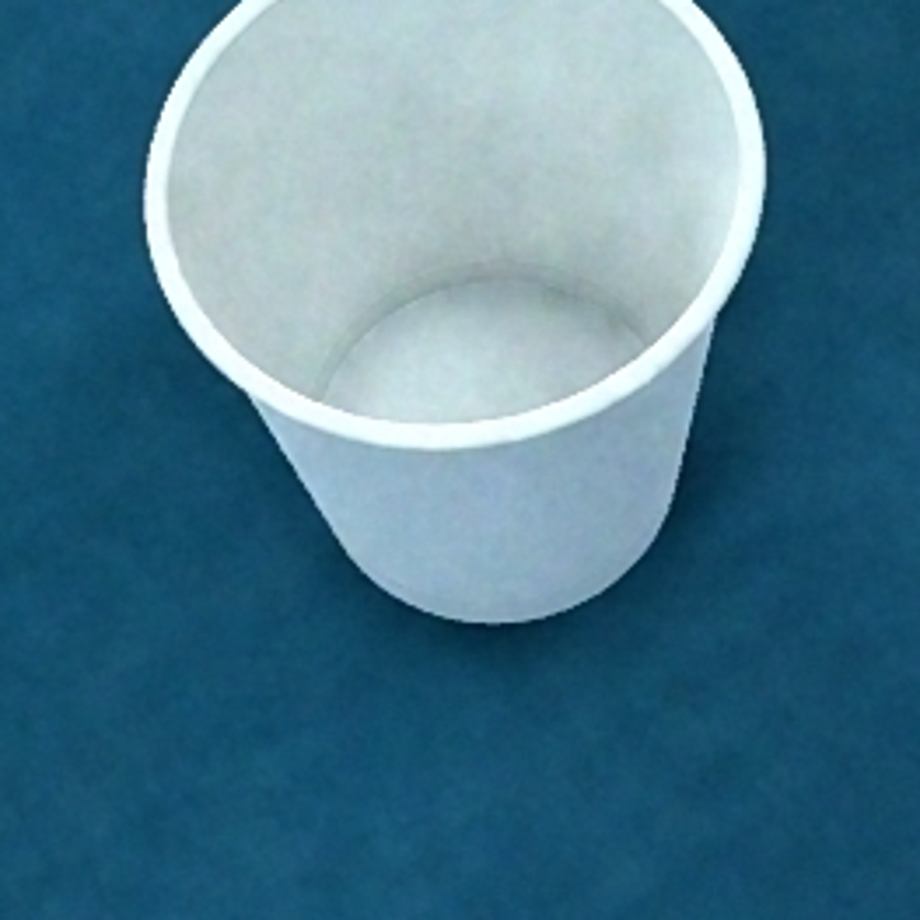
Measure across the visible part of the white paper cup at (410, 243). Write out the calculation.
Physical size ≈ 7.1 cm
Edges: (150, 160), (709, 339)
Size in pixels = √((709 − 150)² + (339 − 160)²) = 587 px
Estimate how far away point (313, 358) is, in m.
0.325
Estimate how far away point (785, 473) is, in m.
0.323
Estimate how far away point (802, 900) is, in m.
0.296
